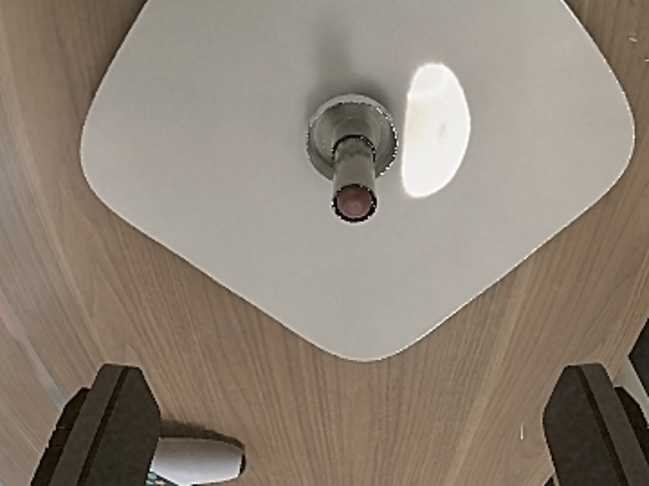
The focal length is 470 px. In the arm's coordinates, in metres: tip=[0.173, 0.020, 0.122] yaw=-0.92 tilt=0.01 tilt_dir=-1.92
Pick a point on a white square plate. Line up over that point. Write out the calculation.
White square plate: at (485, 49)
Spot straight below the gripper: (351, 208)
Offset right in the image ≈ 0.057 m
Offset up in the image ≈ 0.041 m
Image right, in the arm's axes = (cos(yaw), sin(yaw)) = (cos(-0.92), sin(-0.92)) = (0.606, -0.796)
Image up, in the arm's axes = (-sin(yaw), cos(yaw)) = (0.796, 0.606)
Move = offset right × image right + offset up × image up = 0.057 × (0.606, -0.796) + 0.041 × (0.796, 0.606) = (0.067, -0.021) m
Target = tip + move = (0.173, 0.020) + (0.067, -0.021) = (0.240, -0.001) m
Distance to move = √(0.067² + (-0.021)²) = 0.070 m
Lined up already (within 0.02 m)? 0.070 ≥ 0.02, so no
